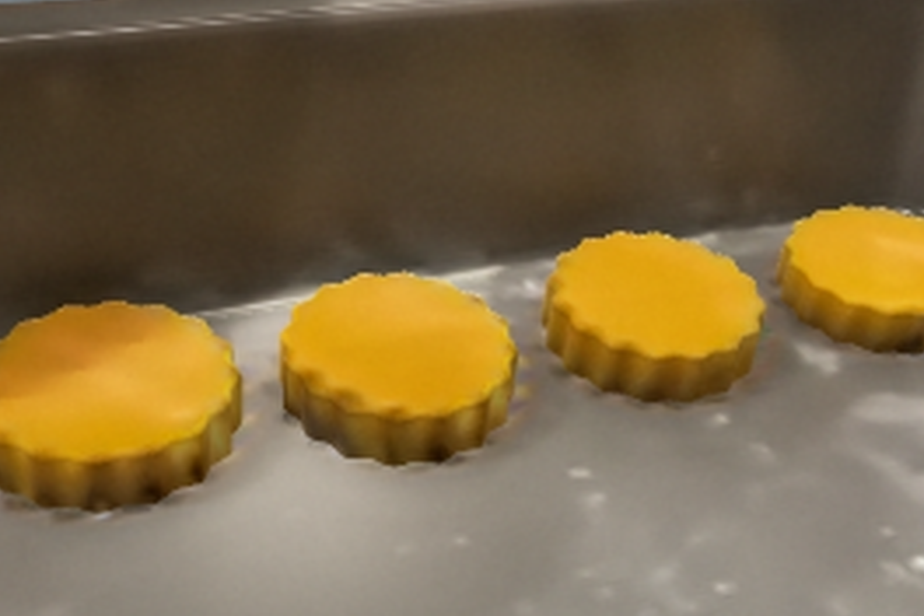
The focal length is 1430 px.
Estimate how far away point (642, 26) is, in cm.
24.9
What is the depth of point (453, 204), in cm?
24.5
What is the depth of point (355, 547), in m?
0.194
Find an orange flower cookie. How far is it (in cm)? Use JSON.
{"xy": [425, 355], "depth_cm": 21.5}
